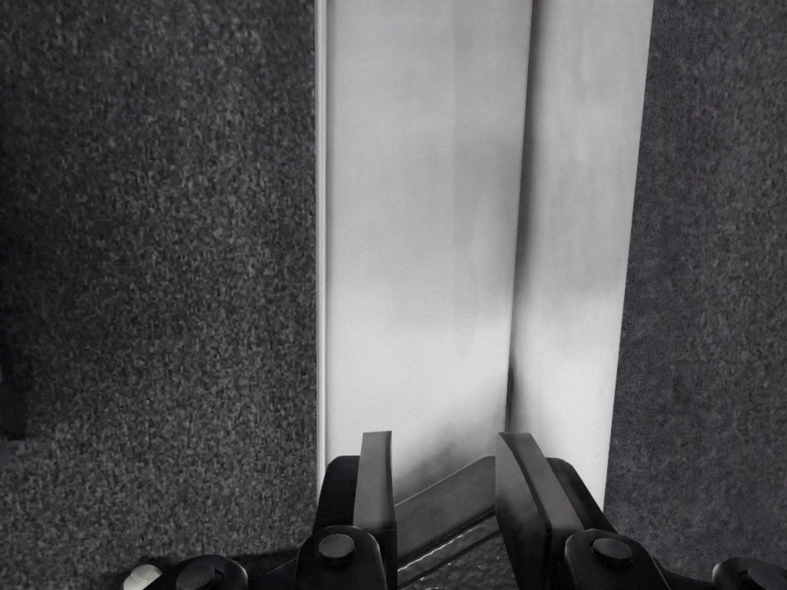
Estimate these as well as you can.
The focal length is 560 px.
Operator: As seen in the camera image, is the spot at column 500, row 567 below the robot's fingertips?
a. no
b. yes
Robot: b.
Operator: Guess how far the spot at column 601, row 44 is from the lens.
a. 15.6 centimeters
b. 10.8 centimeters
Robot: a.
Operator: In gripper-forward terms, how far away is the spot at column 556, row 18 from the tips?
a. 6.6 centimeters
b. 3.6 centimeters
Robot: a.
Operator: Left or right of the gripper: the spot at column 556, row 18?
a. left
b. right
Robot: b.
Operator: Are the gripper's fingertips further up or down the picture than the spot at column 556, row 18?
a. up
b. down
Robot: b.
